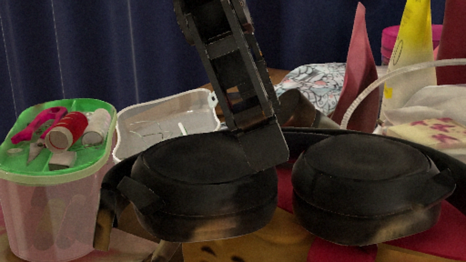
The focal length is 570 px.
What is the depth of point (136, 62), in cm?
111.1
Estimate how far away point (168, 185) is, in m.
0.257
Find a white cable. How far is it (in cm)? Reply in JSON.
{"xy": [408, 67], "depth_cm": 38.3}
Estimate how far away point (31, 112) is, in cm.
45.3
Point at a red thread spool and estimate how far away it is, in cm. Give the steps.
Pixel: (64, 137)
Opposite edges: (57, 122), (76, 141)
Apparent size = sqrt((76 - 57)^2 + (141 - 122)^2) = 27 px
Real size ≈ 1.8 cm
Distance from the camera = focal length * real size / apparent size = 570 * 1.8 / 27 = 38.0 cm
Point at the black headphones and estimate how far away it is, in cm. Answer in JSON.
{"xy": [409, 194], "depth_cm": 25.2}
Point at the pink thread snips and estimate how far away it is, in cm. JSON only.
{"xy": [49, 112], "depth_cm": 44.2}
